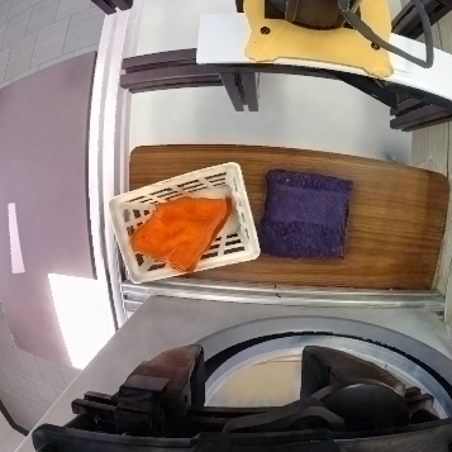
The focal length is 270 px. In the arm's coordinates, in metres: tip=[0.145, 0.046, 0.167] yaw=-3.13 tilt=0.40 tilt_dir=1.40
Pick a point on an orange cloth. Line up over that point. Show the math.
Orange cloth: pixel (196, 219)
Spot straight below the gripper: (261, 243)
Offset right in the image ≈ -0.077 m
Offset up in the image ≈ 0.028 m
Image right, in the arm's axes = (cos(yaw), sin(yaw)) = (cos(-3.13), sin(-3.13)) = (-1.000, -0.012)
Image up, in the arm's axes = (-sin(yaw), cos(yaw)) = (0.012, -1.000)
Move = offset right × image right + offset up × image up = -0.077 × (-1.000, -0.012) + 0.028 × (0.012, -1.000) = (0.077, -0.027) m
Target = tip + move = (0.145, 0.046) + (0.077, -0.027) = (0.222, 0.019) m
Distance to move = √(0.077² + (-0.027)²) = 0.082 m
Already lined up (within 0.02 m)? 0.082 ≥ 0.02, so no
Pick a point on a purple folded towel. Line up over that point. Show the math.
Purple folded towel: pixel (305, 224)
Spot straight below the gripper: (261, 243)
Offset right in the image ≈ 0.052 m
Offset up in the image ≈ 0.024 m
Image right, in the arm's axes = (cos(yaw), sin(yaw)) = (cos(-3.13), sin(-3.13)) = (-1.000, -0.012)
Image up, in the arm's axes = (-sin(yaw), cos(yaw)) = (0.012, -1.000)
Move = offset right × image right + offset up × image up = 0.052 × (-1.000, -0.012) + 0.024 × (0.012, -1.000) = (-0.052, -0.025) m
Target = tip + move = (0.145, 0.046) + (-0.052, -0.025) = (0.093, 0.021) m
Distance to move = √((-0.052)² + (-0.025)²) = 0.058 m
Already lined up (within 0.02 m)? 0.058 ≥ 0.02, so no
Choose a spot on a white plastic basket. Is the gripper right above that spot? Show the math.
White plastic basket: pixel (120, 231)
Spot straight below the gripper: (261, 243)
Offset right in the image ≈ -0.156 m
Offset up in the image ≈ 0.023 m
Image right, in the arm's axes = (cos(yaw), sin(yaw)) = (cos(-3.13), sin(-3.13)) = (-1.000, -0.012)
Image up, in the arm's axes = (-sin(yaw), cos(yaw)) = (0.012, -1.000)
Move = offset right × image right + offset up × image up = -0.156 × (-1.000, -0.012) + 0.023 × (0.012, -1.000) = (0.156, -0.021) m
Target = tip + move = (0.145, 0.046) + (0.156, -0.021) = (0.301, 0.025) m
Distance to move = √(0.156² + (-0.021)²) = 0.157 m
Lined up (within 0.02 m)? 0.157 ≥ 0.02, so no
